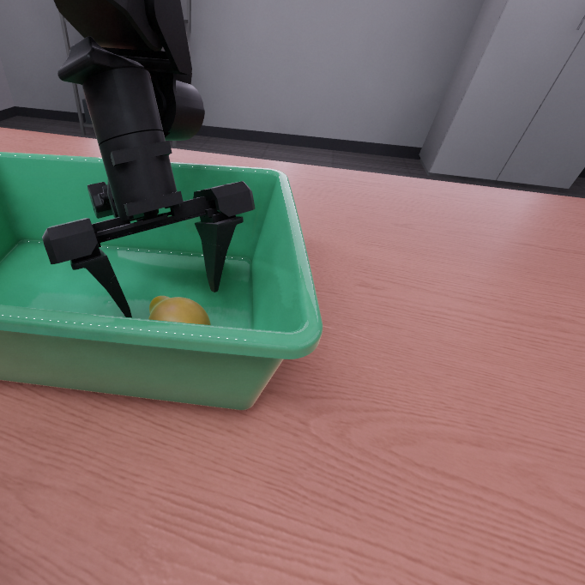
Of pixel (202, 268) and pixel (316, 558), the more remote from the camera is pixel (202, 268).
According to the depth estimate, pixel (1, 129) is 750 mm from the camera.
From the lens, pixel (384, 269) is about 535 mm away.
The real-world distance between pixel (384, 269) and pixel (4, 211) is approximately 546 mm.
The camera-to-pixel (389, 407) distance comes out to 355 mm.
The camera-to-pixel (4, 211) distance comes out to 367 mm.
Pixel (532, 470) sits 346 mm from the camera.
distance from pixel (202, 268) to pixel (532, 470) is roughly 365 mm
